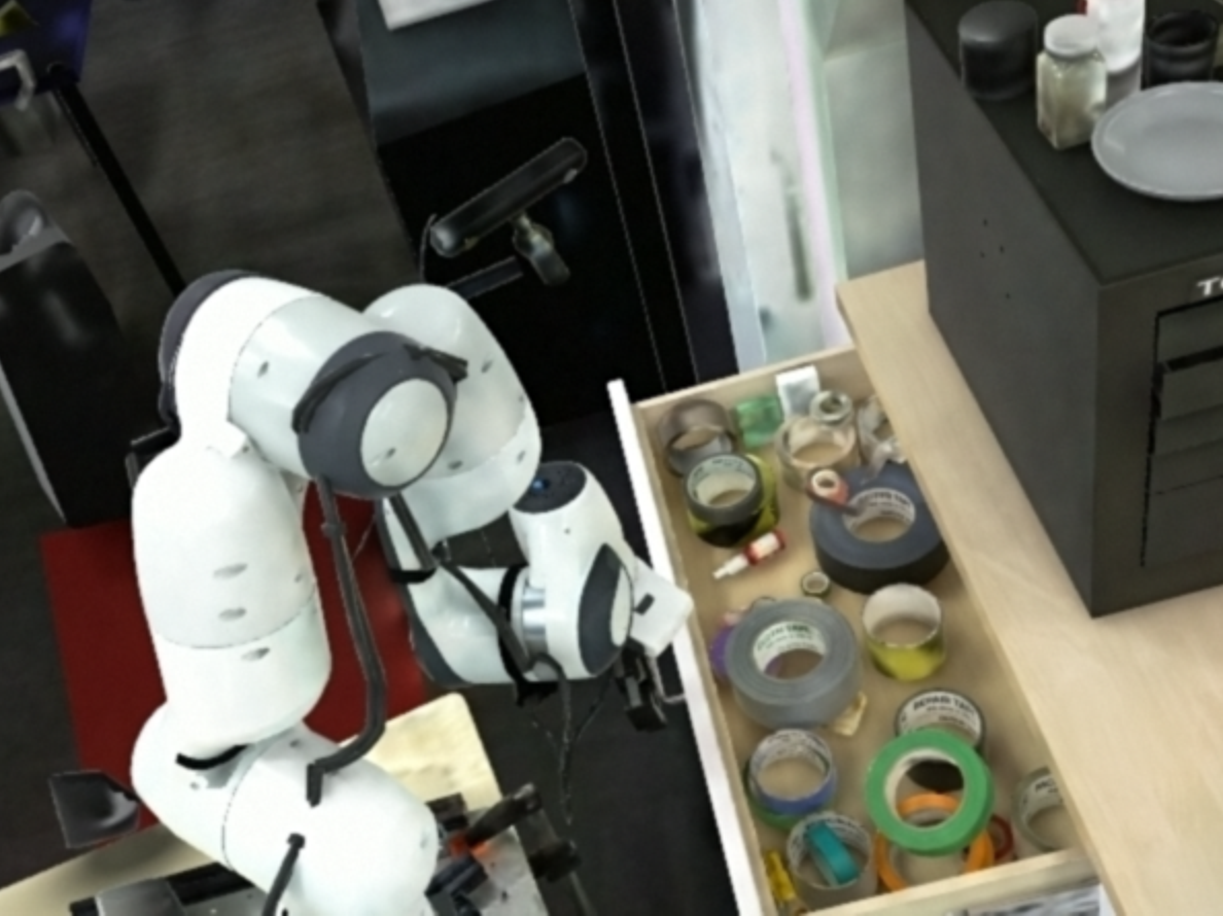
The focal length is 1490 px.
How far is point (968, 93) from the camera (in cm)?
129.6
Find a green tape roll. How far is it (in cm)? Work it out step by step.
Position in the image: (966, 814)
Opposite edges: (883, 747), (975, 839)
Span in the image = √((975 - 883)² + (839 - 747)²) = 130 px
Real span ≈ 11.9 cm
Depth = focal length × real span / span in the image = 1490 × 11.9 / 130 = 136.4 cm
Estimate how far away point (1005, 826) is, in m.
1.399
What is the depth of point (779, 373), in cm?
181.3
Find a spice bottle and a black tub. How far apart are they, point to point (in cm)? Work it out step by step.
Spice bottle: pixel (1075, 71), depth ≈ 116.2 cm
Black tub: pixel (1001, 58), depth ≈ 124.6 cm
Gap across the image ≈ 4.3 cm
Depth gap = 124.6 - 116.2 = 8.4 cm
Straight-line distance = √(gap across the image² + depth gap²) = √(4.3² + 8.4²) = 9.4 cm
